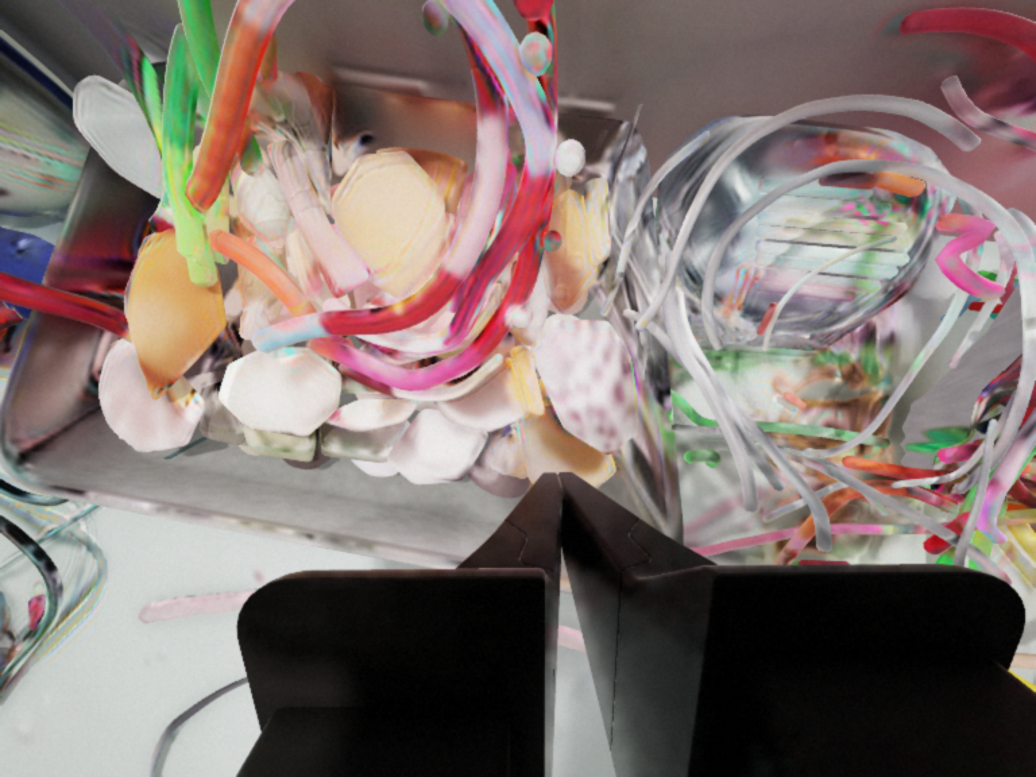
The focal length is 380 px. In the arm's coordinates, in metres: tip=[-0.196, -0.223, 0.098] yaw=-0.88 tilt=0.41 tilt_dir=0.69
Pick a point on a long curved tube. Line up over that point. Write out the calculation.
Long curved tube: at (251, 55)
Spot straight below the gripper: (545, 476)
Offset right in the picture ≈ -0.086 m
Offset up in the picture ≈ 0.125 m
Picture right, in the arm's axes = (cos(yaw), sin(yaw)) = (cos(-0.88), sin(-0.88)) = (0.637, -0.771)
Picture up, in the arm's axes = (-sin(yaw), cos(yaw)) = (0.771, 0.637)
Move = offset right × picture right + offset up × picture up = -0.086 × (0.637, -0.771) + 0.125 × (0.771, 0.637) = (0.042, 0.146) m
Target = tip + move = (-0.196, -0.223) + (0.042, 0.146) = (-0.154, -0.077) m
Distance to move = √(0.042² + 0.146²) = 0.152 m
Already lined up (within 0.02 m)? 0.152 ≥ 0.02, so no
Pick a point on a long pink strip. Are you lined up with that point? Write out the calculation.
Long pink strip: at (235, 600)
Spot straight below the gripper: (545, 476)
Offset right in the picture ≈ -0.135 m
Offset up in the picture ≈ -0.052 m
Picture right, in the arm's axes = (cos(yaw), sin(yaw)) = (cos(-0.88), sin(-0.88)) = (0.637, -0.771)
Picture up, in the arm's axes = (-sin(yaw), cos(yaw)) = (0.771, 0.637)
Move = offset right × picture right + offset up × picture up = -0.135 × (0.637, -0.771) + (-0.052) × (0.771, 0.637) = (-0.126, 0.071) m
Target = tip + move = (-0.196, -0.223) + (-0.126, 0.071) = (-0.322, -0.152) m
Distance to move = √((-0.126)² + 0.071²) = 0.145 m
Lined up (within 0.02 m)? 0.145 ≥ 0.02, so no
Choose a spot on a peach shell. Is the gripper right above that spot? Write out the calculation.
Peach shell: at (406, 203)
Spot straight below the gripper: (545, 476)
Offset right in the picture ≈ -0.056 m
Offset up in the picture ≈ 0.114 m
Picture right, in the arm's axes = (cos(yaw), sin(yaw)) = (cos(-0.88), sin(-0.88)) = (0.637, -0.771)
Picture up, in the arm's axes = (-sin(yaw), cos(yaw)) = (0.771, 0.637)
Move = offset right × picture right + offset up × picture up = -0.056 × (0.637, -0.771) + 0.114 × (0.771, 0.637) = (0.052, 0.116) m
Target = tip + move = (-0.196, -0.223) + (0.052, 0.116) = (-0.144, -0.107) m
Distance to move = √(0.052² + 0.116²) = 0.127 m
Lined up (within 0.02 m)? 0.127 ≥ 0.02, so no
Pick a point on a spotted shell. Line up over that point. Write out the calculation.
Spotted shell: at (592, 413)
Spot straight below the gripper: (545, 476)
Offset right in the picture ≈ 0.020 m
Offset up in the picture ≈ 0.026 m
Picture right, in the arm's axes = (cos(yaw), sin(yaw)) = (cos(-0.88), sin(-0.88)) = (0.637, -0.771)
Picture up, in the arm's axes = (-sin(yaw), cos(yaw)) = (0.771, 0.637)
Move = offset right × picture right + offset up × picture up = 0.020 × (0.637, -0.771) + 0.026 × (0.771, 0.637) = (0.033, 0.001) m
Target = tip + move = (-0.196, -0.223) + (0.033, 0.001) = (-0.163, -0.222) m
Distance to move = √(0.033² + 0.001²) = 0.033 m
Already lined up (within 0.02 m)? 0.033 ≥ 0.02, so no
